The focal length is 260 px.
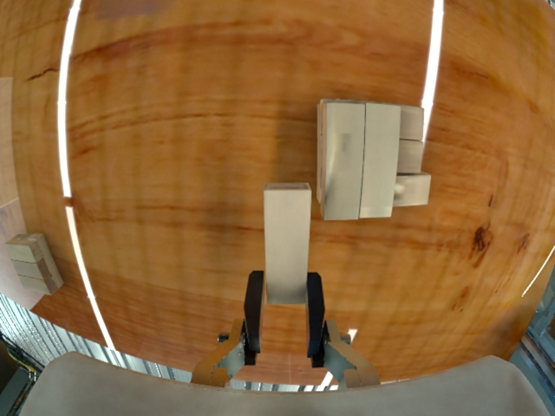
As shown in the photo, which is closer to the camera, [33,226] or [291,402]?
[291,402]

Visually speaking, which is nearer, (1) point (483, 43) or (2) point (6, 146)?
(1) point (483, 43)

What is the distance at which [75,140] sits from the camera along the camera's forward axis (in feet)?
0.608

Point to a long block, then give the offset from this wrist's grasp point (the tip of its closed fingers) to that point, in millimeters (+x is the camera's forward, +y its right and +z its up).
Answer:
[285,198], offset (-31, -1, 53)

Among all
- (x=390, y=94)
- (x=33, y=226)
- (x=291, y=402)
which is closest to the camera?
(x=291, y=402)

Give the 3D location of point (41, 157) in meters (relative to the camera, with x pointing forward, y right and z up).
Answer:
(0.189, -0.257, 0.055)

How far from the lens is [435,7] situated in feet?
0.466

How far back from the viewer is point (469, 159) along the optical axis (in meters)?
0.192

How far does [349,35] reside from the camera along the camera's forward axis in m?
0.158

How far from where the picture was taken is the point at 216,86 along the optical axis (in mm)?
174

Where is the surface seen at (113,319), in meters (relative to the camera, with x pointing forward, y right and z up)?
(0.267, -0.218, -0.148)

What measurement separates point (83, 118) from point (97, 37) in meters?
0.076

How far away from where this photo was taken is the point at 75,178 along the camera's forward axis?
0.199m

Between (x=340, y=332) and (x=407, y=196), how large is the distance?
7.06 inches

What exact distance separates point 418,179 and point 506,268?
242 mm

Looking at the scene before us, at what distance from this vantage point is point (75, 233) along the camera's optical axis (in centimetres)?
22.1

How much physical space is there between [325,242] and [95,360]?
0.630 ft

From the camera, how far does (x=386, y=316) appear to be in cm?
25.8
